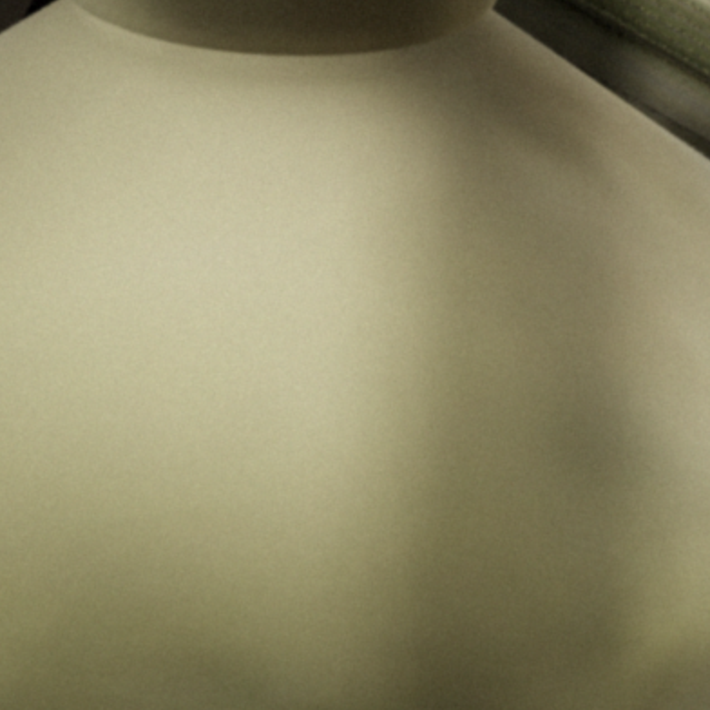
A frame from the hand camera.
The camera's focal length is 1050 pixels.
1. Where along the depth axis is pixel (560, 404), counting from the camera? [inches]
The image puts pixel (560, 404) at a depth of 2 inches.
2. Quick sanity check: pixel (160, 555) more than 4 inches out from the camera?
No
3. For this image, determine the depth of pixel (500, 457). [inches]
Pixel (500, 457) has a depth from the camera of 2 inches.
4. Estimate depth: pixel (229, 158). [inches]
The image puts pixel (229, 158) at a depth of 2 inches.
